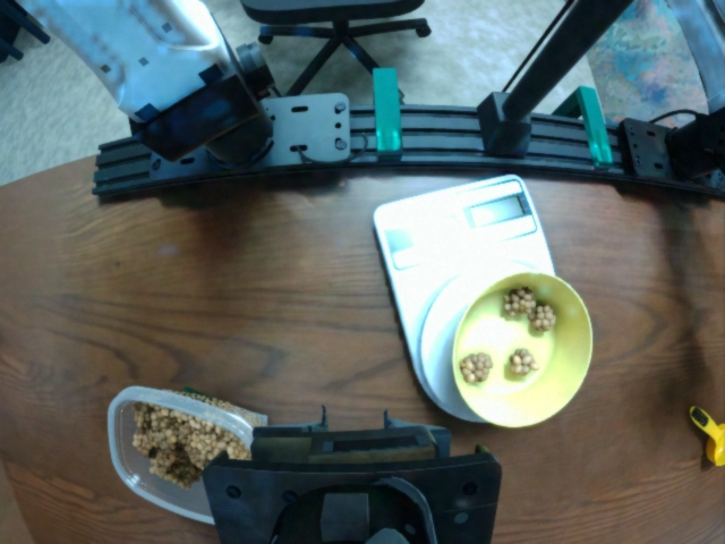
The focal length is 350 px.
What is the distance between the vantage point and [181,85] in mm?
142

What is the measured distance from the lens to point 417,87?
1091 millimetres

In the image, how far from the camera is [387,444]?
112 millimetres

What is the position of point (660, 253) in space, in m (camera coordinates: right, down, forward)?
(0.363, -0.023, 0.319)

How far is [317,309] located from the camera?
323 millimetres

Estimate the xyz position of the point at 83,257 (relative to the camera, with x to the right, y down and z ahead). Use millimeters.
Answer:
(-338, -17, 331)

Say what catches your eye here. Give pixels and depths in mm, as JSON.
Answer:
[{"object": "clear plastic container", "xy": [172, 499], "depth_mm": 251}]

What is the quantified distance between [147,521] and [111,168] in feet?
1.45

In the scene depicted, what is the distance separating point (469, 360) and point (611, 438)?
252 mm

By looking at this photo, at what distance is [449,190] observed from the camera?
0.31m

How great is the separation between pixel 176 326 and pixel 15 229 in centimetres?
34.4

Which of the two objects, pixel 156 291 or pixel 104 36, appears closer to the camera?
pixel 104 36

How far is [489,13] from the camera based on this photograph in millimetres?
1104

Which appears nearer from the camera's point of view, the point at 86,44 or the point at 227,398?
the point at 86,44

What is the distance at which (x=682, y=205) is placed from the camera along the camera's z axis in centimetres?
32.1

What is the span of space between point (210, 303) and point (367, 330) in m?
0.16

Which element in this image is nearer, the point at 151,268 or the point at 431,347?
the point at 431,347

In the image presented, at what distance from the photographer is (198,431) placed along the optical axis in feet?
0.89
